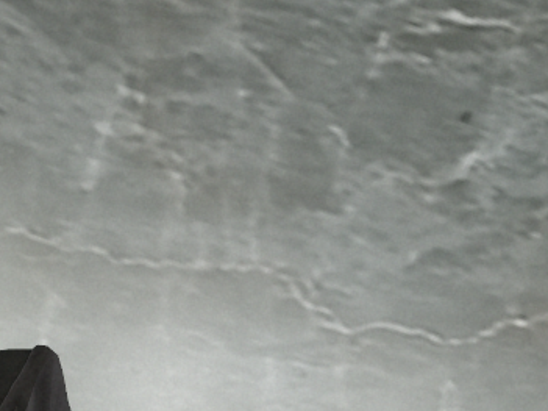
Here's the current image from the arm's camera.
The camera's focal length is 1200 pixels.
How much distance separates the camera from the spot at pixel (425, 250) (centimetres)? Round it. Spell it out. sixteen centimetres
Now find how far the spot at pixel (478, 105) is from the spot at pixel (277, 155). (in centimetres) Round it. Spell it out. three centimetres
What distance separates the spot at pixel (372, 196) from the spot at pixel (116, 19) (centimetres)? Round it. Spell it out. four centimetres
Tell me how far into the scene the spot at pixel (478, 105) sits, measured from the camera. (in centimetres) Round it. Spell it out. fifteen centimetres
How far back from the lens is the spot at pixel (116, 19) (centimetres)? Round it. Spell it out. fifteen centimetres
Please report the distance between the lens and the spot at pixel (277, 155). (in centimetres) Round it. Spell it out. sixteen centimetres
